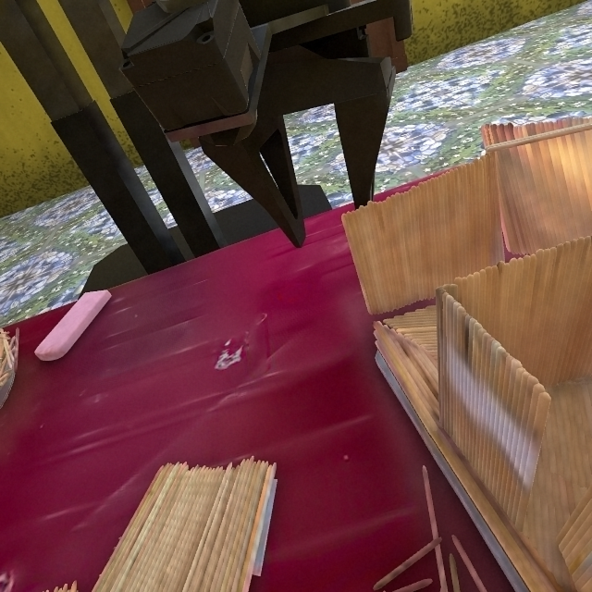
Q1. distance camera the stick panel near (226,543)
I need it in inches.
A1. approximately 5.9 in

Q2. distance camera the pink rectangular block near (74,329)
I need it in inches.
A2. approximately 11.4 in

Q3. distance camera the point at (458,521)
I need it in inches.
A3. approximately 5.3 in

